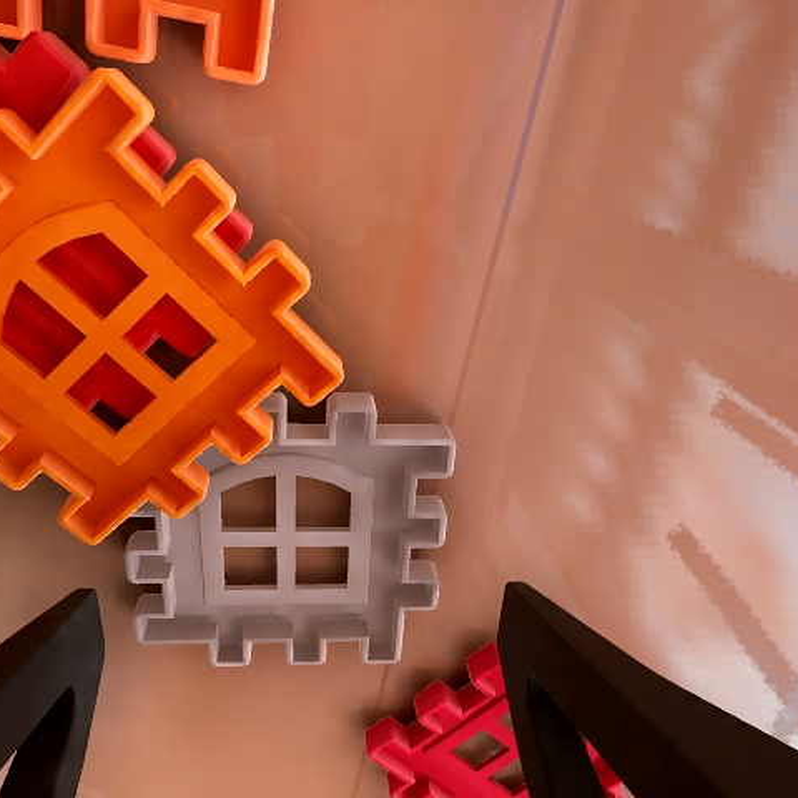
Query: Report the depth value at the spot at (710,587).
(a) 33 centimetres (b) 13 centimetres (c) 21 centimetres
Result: b
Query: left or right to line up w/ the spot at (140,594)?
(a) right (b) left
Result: b
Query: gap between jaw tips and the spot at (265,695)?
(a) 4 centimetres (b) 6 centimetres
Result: a
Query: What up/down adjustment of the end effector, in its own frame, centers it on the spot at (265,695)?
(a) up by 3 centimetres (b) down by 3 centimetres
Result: b
